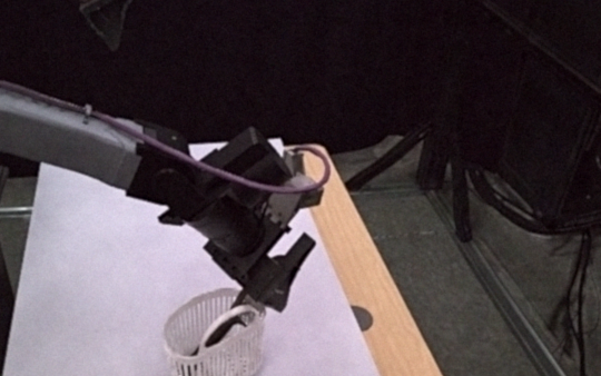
Prompt: i need the depth for the surface at (347, 295)
[meters]
Response: 1.03 m.

Prompt: Looking at this photo, what's the depth of the surface at (457, 261), in meters?
Response: 2.11 m.

Prompt: Give the depth of the surface at (431, 17) relative to the camera. [meters]
Response: 2.32 m.

Prompt: depth from camera for the surface at (338, 185)
[meters]
Response: 1.31 m.

Prompt: I want to know how far the surface at (247, 75) is from the camera. [meters]
Response: 2.14 m.

Prompt: So how far is the surface at (382, 97) from the surface at (6, 367), in meters?
Response: 1.79 m.

Prompt: Could you figure out which of the surface at (6, 367) and the surface at (382, 97) is farther away?
Response: The surface at (382, 97).

Prompt: Estimate the distance that separates the surface at (338, 185) and the surface at (457, 261). [meters]
Response: 0.94 m.

